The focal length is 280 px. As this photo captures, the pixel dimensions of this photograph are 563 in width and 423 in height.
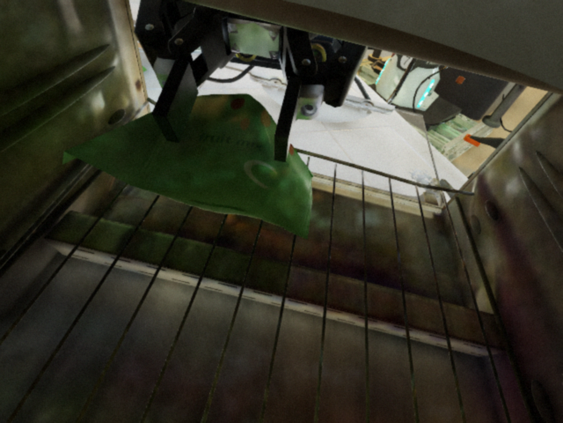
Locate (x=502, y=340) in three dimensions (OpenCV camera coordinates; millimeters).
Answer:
(118, 69, 149)

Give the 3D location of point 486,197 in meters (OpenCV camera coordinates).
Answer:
(0.139, -0.009, 0.190)

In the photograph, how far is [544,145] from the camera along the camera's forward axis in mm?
156

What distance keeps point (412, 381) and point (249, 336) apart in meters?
0.078

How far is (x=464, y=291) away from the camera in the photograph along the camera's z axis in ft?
0.616

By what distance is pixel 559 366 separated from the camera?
121mm

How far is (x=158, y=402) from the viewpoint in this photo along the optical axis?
0.124 meters

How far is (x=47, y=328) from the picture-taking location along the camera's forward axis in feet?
0.443

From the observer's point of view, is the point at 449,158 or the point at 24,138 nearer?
the point at 24,138

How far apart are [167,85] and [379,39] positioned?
110mm

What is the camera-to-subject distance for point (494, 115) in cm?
83.6

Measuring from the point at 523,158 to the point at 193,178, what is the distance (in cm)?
19.2

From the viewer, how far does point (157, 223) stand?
185mm

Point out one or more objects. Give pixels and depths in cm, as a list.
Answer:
- oven rack (366, 325): 13.2 cm
- green snack pack (229, 169): 14.5 cm

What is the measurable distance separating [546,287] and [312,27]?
6.32 inches

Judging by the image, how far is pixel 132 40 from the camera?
0.583 feet

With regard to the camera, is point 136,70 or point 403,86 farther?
point 403,86

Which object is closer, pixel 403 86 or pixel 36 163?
pixel 36 163
